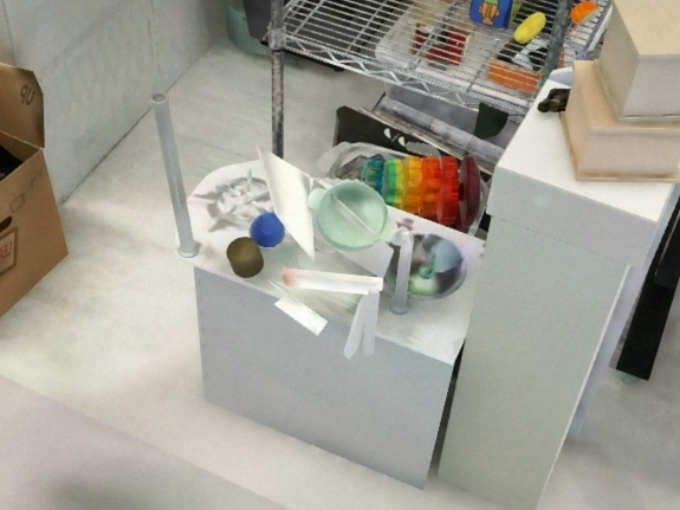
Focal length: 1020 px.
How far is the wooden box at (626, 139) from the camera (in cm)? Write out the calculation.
Physical size ≈ 18.8 cm
Edge pixels: (563, 111), (679, 163)
Size in pixels = sqrt((679 - 563)^2 + (163 - 111)^2) = 127 px
Distance = focal length * physical size / size in pixels = 1020 * 18.8 / 127 = 151.0 cm
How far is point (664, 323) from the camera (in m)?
2.264
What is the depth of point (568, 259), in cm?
150.2
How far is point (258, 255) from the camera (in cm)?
176.1
